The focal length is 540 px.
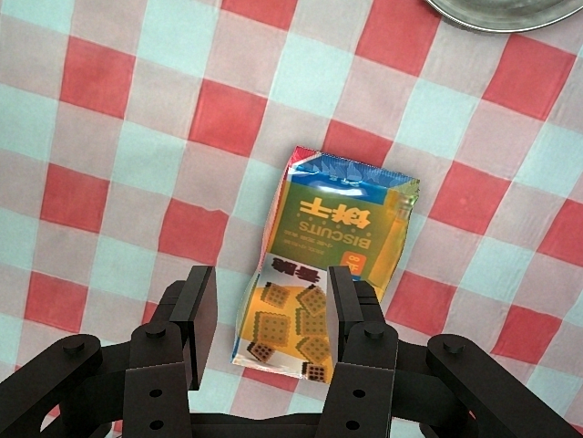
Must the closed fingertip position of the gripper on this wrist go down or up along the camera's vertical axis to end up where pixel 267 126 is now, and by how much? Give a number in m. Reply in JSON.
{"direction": "up", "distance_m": 0.083}

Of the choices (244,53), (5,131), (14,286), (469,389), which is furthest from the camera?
(14,286)

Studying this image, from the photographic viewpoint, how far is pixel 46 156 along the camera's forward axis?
347 millimetres

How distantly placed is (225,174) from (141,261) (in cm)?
8.7

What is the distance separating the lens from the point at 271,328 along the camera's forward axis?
0.363 m

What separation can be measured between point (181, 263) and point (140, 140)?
87 millimetres

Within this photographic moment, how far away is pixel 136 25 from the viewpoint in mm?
314

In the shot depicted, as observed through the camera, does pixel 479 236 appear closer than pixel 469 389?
No

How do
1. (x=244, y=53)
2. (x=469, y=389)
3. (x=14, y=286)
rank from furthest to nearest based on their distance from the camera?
(x=14, y=286)
(x=244, y=53)
(x=469, y=389)

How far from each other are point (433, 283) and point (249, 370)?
0.487 ft

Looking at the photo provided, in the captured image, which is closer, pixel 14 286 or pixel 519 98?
pixel 519 98

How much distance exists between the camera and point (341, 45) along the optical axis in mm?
317

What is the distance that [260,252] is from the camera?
36.8 cm

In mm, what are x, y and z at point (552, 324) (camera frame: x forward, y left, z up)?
(384, -184, -74)

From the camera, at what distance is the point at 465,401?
11.7 cm

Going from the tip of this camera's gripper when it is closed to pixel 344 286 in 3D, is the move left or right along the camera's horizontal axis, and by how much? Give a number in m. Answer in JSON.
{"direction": "right", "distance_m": 0.022}

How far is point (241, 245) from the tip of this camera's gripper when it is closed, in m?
0.193

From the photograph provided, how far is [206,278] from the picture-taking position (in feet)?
0.541

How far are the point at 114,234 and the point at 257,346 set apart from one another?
0.123 metres

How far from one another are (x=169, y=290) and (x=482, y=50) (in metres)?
0.242

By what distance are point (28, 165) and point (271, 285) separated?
0.568 ft

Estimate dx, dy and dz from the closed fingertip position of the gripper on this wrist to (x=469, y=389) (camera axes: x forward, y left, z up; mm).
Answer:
(-60, -44, -10)

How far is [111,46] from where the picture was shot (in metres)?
0.319

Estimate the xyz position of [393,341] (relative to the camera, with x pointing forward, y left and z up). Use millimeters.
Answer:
(131, -25, -30)

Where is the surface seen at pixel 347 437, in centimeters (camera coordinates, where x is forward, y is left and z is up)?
(9.5, -1.0, -3.8)

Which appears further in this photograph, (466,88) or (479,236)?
(479,236)

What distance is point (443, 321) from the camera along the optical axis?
1.242ft
